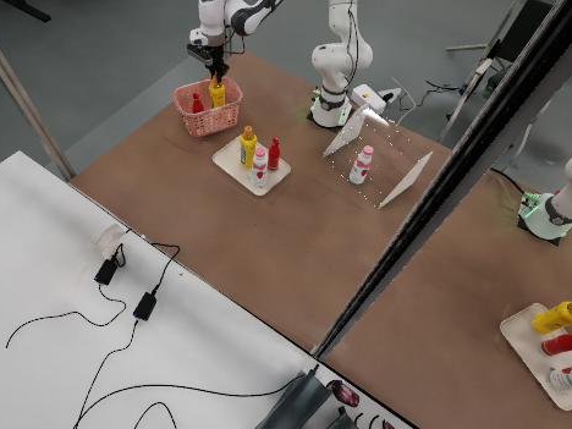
The z-distance from the camera to the transparent rack located at 379,160 is 1.6 m.
The distance between the lens and the spot at pixel 476,235 is 1.6 m.
The distance between the lens and the pink basket located at 191,125 is 1.6 m.
Out of the beige tray located at 227,157 and the yellow drink bottle located at 548,320, the one further from the camera is the beige tray.
